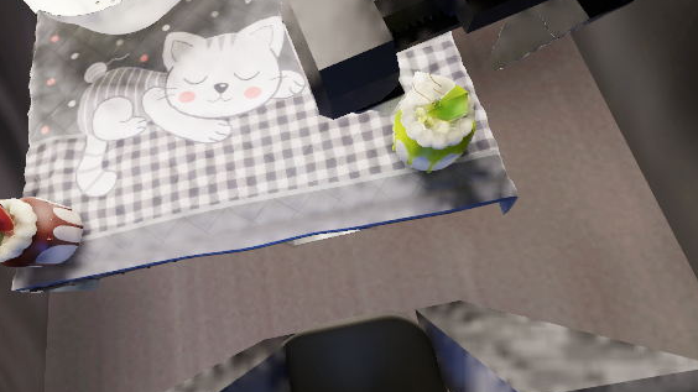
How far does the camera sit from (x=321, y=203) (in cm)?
28.8

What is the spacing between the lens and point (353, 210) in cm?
28.4

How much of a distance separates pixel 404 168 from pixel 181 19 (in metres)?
0.333

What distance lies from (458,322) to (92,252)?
603 mm

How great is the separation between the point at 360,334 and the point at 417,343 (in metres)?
0.137

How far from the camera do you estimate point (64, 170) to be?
1.058 ft

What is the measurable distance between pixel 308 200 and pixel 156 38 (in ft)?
0.952

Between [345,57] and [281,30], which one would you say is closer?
[345,57]

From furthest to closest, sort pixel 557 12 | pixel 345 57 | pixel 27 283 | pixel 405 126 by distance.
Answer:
pixel 27 283 > pixel 405 126 > pixel 557 12 > pixel 345 57

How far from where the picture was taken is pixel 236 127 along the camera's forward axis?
31.9cm

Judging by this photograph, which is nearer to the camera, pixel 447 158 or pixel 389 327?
pixel 447 158

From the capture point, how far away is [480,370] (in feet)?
1.152

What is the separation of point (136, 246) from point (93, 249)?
0.049 m

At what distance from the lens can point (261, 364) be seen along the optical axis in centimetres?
59.6

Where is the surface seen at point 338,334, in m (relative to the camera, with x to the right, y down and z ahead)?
(-0.026, 0.348, 0.745)

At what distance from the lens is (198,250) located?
286 millimetres

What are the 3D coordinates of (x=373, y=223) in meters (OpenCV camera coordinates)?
(0.022, 0.025, 0.277)

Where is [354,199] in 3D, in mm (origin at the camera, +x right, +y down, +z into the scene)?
(5, 4, 287)

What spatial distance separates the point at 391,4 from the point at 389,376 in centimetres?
77.2

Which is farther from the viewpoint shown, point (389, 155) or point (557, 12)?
point (389, 155)

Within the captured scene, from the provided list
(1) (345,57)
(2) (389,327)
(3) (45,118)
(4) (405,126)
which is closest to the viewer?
(1) (345,57)

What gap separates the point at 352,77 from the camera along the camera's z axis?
0.131m

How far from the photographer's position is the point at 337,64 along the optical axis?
0.417 feet
